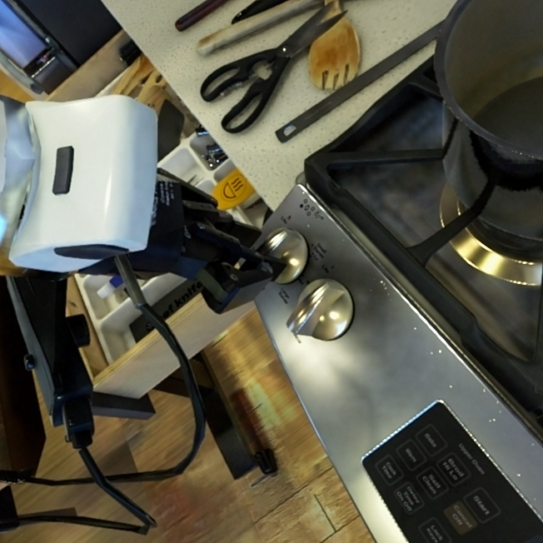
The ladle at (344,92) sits 46.1 cm from the camera.
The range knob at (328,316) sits 33.8 cm from the camera.
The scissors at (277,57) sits 50.6 cm from the camera.
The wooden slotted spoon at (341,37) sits 48.6 cm from the camera.
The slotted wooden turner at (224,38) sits 56.0 cm from the camera.
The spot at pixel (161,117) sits 72.9 cm from the camera.
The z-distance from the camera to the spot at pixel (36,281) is 24.6 cm.
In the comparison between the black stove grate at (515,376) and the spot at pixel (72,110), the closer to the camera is the spot at pixel (72,110).
